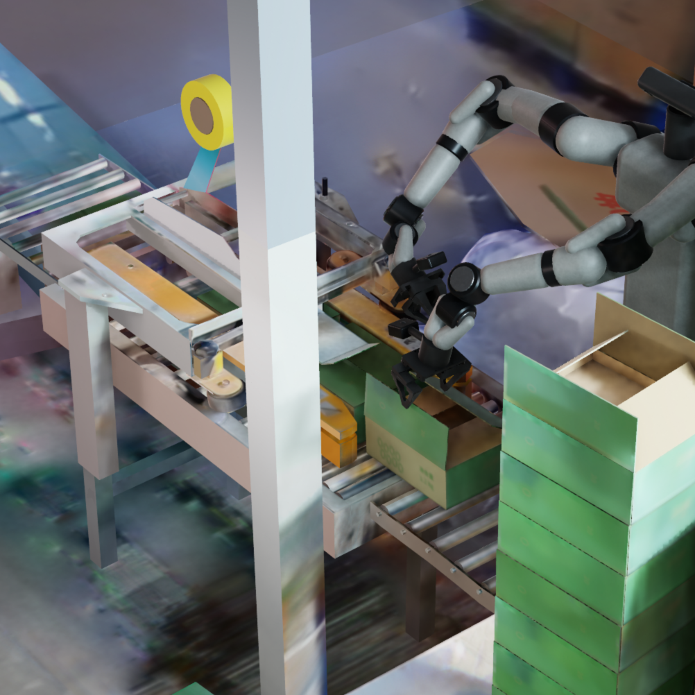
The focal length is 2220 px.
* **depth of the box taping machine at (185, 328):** 4.27 meters.
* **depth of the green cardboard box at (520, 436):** 3.07 meters.
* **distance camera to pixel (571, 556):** 3.10 meters.
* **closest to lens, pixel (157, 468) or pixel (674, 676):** Pixel (674, 676).
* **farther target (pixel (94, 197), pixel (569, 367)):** Pixel (94, 197).
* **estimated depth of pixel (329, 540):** 4.10 meters.
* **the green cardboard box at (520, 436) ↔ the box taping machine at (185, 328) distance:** 1.33 meters.
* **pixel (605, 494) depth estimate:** 2.99 meters.
